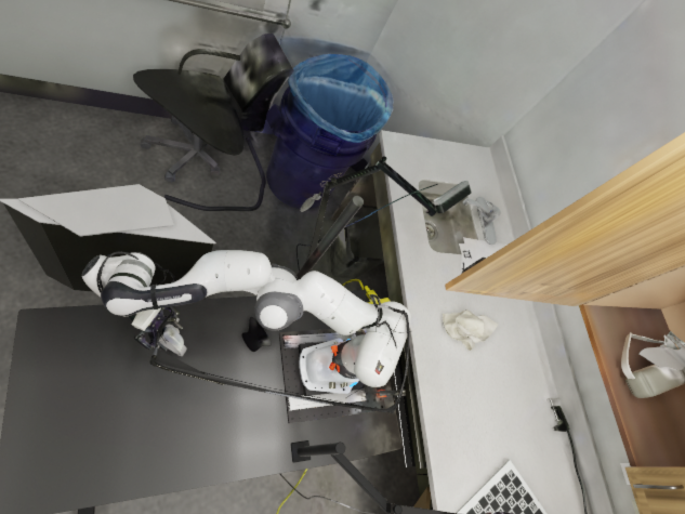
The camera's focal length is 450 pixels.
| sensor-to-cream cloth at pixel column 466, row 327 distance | 1.79 m |
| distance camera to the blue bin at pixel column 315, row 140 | 2.18 m |
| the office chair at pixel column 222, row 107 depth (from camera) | 2.35 m |
